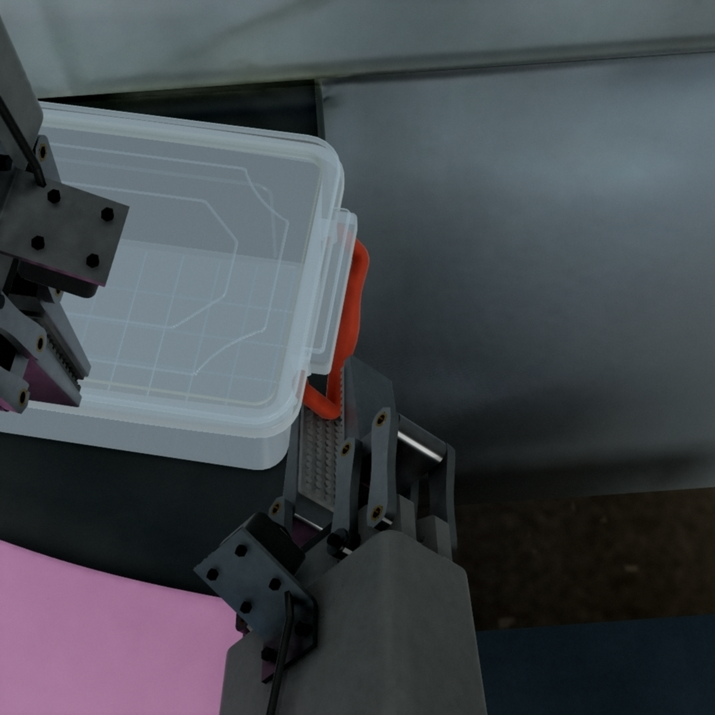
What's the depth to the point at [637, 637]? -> 1.076 m.
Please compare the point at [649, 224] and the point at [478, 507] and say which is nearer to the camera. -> The point at [649, 224].
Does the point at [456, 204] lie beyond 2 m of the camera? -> Nope.
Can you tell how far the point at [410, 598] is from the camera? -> 0.352 m.
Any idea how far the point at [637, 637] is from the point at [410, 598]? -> 0.790 m.
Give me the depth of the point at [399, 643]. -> 0.336 m.
